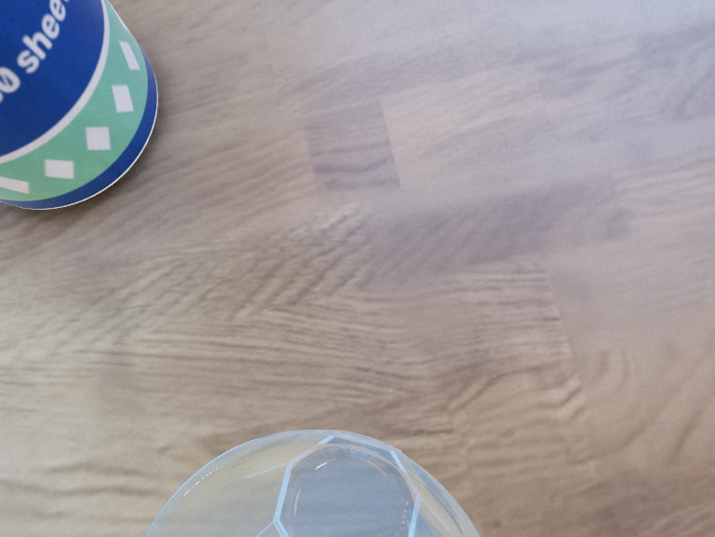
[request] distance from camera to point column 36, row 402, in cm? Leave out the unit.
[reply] 26.0
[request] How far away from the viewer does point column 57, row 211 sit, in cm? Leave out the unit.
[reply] 27.8
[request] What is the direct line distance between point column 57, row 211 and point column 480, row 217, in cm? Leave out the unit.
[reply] 20.3
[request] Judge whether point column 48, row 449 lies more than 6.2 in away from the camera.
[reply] Yes
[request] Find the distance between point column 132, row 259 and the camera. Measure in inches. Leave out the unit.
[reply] 10.7
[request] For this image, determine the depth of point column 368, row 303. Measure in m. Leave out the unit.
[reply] 0.262
